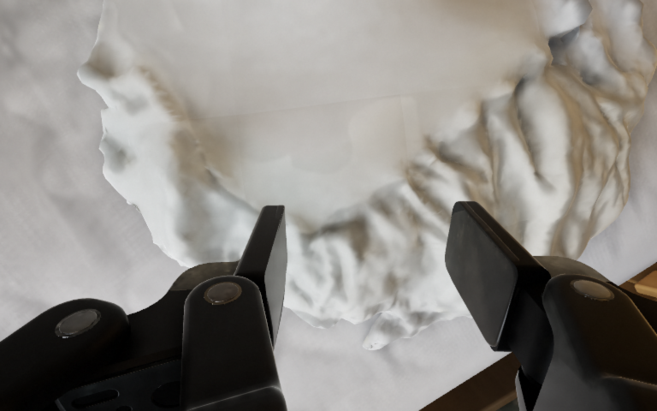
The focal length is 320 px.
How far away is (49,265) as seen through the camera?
0.287 meters

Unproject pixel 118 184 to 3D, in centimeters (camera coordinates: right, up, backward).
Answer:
(-16.3, 1.6, -25.1)

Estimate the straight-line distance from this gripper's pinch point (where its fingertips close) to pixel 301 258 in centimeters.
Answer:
14.3

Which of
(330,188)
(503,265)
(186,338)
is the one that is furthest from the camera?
(330,188)

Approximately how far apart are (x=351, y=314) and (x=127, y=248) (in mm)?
207

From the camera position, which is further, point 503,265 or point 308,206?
point 308,206

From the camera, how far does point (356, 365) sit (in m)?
0.316

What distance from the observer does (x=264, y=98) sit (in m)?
0.243

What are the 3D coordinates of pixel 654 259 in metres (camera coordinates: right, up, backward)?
(0.336, -0.055, -0.333)

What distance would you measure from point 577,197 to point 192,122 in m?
0.317

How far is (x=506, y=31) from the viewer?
247 millimetres

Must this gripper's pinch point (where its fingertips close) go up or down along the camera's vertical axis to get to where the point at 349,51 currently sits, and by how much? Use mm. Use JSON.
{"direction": "up", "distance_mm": 123}

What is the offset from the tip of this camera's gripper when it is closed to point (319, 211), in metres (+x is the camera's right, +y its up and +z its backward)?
(-0.019, 0.004, -0.134)

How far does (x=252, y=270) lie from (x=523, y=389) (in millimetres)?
57

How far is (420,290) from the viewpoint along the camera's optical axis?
0.275 m

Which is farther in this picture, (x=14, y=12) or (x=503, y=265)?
(x=14, y=12)

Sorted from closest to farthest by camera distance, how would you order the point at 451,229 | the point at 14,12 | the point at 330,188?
the point at 451,229, the point at 330,188, the point at 14,12

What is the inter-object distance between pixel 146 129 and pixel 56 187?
0.119 meters

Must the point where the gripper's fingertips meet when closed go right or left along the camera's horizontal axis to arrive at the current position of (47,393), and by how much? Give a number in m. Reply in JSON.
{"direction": "left", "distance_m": 0.047}

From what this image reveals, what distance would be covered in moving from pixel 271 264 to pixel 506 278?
0.161 feet

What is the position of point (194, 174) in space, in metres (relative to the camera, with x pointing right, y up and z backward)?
(-0.091, 0.021, -0.218)

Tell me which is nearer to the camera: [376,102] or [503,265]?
[503,265]

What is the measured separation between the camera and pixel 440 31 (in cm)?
23.9

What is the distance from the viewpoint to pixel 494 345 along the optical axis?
0.071 m

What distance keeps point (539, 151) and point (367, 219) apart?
5.82 inches

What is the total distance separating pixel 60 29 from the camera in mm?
270

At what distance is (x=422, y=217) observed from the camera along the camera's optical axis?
0.786 ft
